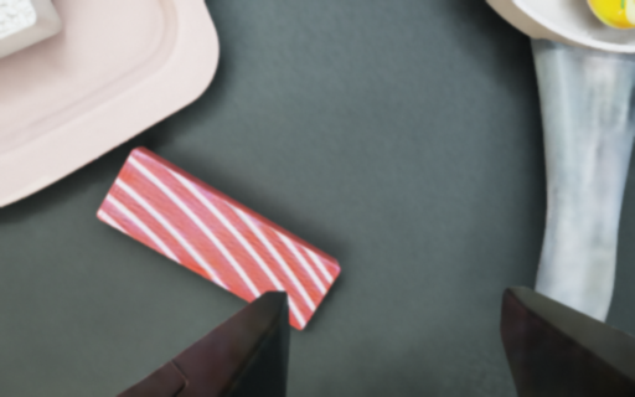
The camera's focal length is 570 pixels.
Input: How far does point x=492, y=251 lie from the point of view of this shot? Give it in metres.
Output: 0.202
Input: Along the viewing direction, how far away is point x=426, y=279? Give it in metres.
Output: 0.201
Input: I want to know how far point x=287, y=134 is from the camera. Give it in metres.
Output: 0.187
